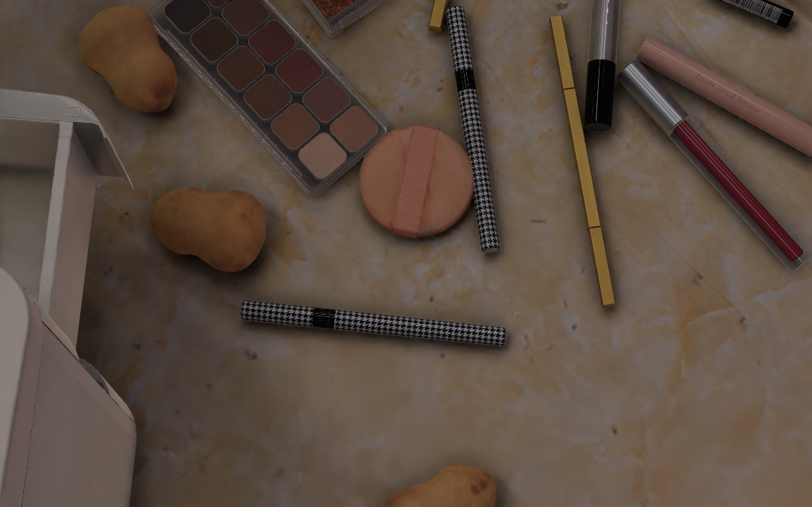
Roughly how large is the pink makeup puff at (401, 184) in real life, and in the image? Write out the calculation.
Physical size: about 5.8 cm
Edge pixels: (360, 197), (470, 165)
Size in pixels = sqrt((470 - 360)^2 + (197 - 165)^2) = 115 px
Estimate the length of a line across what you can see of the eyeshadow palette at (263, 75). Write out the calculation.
Physical size: about 5.4 cm
Edge pixels: (228, 108), (305, 37)
Size in pixels = sqrt((305 - 228)^2 + (108 - 37)^2) = 105 px
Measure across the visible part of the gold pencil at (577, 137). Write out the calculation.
Physical size: about 7.4 cm
Edge pixels: (568, 88), (594, 228)
Size in pixels = sqrt((594 - 568)^2 + (228 - 88)^2) = 142 px
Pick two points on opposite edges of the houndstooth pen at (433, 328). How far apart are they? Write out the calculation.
Physical size: about 9.5 cm
Edge pixels: (313, 317), (505, 336)
Size in pixels = sqrt((505 - 313)^2 + (336 - 317)^2) = 193 px
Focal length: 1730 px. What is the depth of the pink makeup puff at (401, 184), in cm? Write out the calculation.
Depth = focal length * physical size / size in pixels = 1730 * 5.8 / 115 = 87.3 cm
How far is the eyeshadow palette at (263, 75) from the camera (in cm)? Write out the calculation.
Depth = focal length * physical size / size in pixels = 1730 * 5.4 / 105 = 89.0 cm
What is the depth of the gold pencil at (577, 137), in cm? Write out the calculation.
Depth = focal length * physical size / size in pixels = 1730 * 7.4 / 142 = 90.2 cm
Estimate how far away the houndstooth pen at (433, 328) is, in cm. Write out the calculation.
Depth = focal length * physical size / size in pixels = 1730 * 9.5 / 193 = 85.2 cm
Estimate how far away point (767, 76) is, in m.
0.890
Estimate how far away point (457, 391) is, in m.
0.847
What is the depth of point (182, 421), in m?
0.843
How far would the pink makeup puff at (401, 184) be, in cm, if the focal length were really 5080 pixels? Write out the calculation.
Depth = focal length * physical size / size in pixels = 5080 * 5.8 / 115 = 256.2 cm
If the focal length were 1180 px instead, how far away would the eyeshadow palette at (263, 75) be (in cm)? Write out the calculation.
Depth = focal length * physical size / size in pixels = 1180 * 5.4 / 105 = 60.7 cm
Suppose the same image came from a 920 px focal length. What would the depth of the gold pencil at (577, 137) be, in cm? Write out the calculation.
Depth = focal length * physical size / size in pixels = 920 * 7.4 / 142 = 47.9 cm
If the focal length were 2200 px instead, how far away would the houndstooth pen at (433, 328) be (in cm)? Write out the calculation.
Depth = focal length * physical size / size in pixels = 2200 * 9.5 / 193 = 108.3 cm
